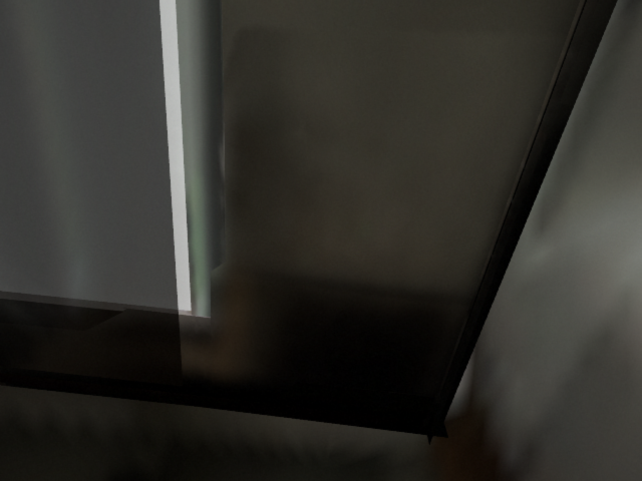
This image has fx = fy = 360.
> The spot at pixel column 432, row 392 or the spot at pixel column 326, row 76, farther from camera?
the spot at pixel column 432, row 392
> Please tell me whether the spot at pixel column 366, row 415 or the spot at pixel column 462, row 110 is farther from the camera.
the spot at pixel column 366, row 415
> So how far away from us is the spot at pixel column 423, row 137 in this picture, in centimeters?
119.8 centimeters
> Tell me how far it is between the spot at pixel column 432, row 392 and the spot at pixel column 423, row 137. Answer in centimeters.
119.3 centimeters
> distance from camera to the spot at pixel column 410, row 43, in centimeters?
108.1 centimeters
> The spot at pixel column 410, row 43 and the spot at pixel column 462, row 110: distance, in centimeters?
26.3 centimeters
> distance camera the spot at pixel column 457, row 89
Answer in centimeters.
113.1 centimeters
